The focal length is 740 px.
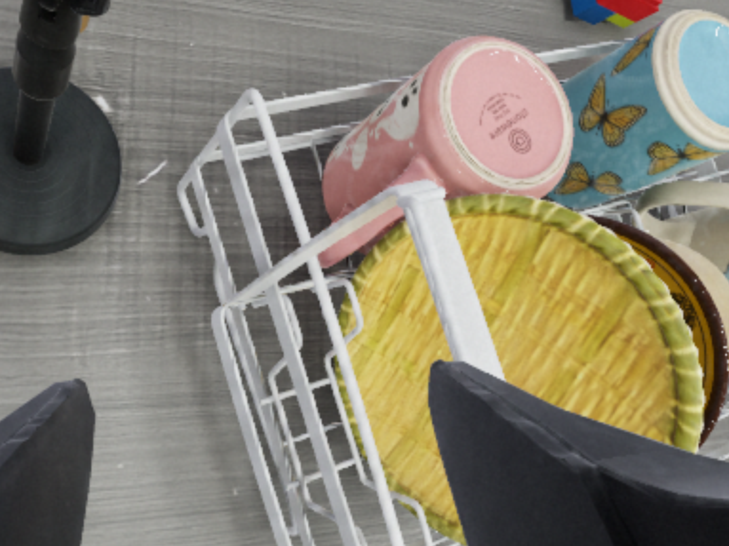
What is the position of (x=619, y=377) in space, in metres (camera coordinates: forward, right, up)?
(0.345, 0.110, -0.047)

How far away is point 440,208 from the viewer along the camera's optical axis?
9.10 inches

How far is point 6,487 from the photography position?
0.094 meters

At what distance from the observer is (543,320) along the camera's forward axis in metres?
0.363

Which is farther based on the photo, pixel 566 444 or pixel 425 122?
pixel 425 122

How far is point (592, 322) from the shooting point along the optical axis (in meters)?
0.348

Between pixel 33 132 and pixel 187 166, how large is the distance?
120 millimetres

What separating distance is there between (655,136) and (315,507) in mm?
284

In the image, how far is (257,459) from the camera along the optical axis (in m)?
0.362

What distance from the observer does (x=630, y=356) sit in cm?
33.9

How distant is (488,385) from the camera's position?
0.419ft

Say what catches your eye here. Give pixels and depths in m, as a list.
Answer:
- blue mug (680, 107): 0.444 m
- black microphone stand (25, 136): 0.365 m

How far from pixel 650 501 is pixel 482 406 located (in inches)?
1.70

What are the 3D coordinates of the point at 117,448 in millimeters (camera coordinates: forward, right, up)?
(406, -142, -101)

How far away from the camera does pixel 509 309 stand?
371 millimetres

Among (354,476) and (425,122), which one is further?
(354,476)

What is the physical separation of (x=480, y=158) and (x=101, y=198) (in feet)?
0.698

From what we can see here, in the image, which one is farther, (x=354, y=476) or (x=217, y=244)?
(x=354, y=476)
